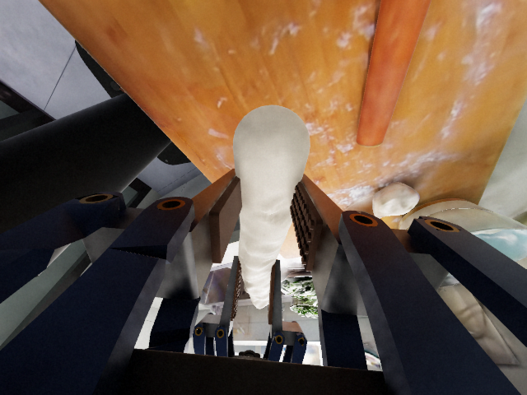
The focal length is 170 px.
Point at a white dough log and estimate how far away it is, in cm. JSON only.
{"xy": [268, 174], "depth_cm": 7.3}
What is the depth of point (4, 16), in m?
0.760
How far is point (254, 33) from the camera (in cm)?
16.0
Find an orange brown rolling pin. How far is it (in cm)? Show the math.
Position in the image: (390, 68)
Edges: (369, 64), (405, 76)
Apparent size = sqrt((405 - 369)^2 + (76 - 64)^2) = 38 px
Real size: about 3.3 cm
Distance = focal length * real size / apparent size = 170 * 3.3 / 38 = 14.8 cm
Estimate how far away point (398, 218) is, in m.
0.329
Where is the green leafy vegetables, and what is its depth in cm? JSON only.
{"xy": [303, 310], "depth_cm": 66.6}
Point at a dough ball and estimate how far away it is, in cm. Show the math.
Position in the image: (384, 203)
Edges: (393, 182), (398, 214)
Apparent size = sqrt((398 - 393)^2 + (214 - 182)^2) = 32 px
Real size: about 5.5 cm
Distance = focal length * real size / apparent size = 170 * 5.5 / 32 = 29.2 cm
